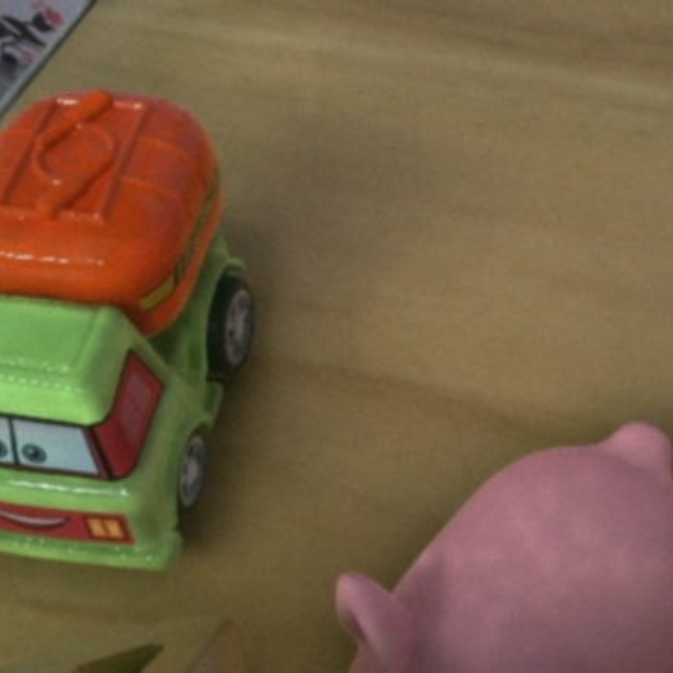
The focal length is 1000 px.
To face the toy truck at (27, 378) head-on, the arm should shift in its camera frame up.
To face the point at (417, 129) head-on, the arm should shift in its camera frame up.
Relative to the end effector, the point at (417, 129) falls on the left.
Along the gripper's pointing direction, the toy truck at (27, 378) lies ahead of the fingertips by 1.8 centimeters.
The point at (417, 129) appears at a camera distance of 16.8 centimeters.
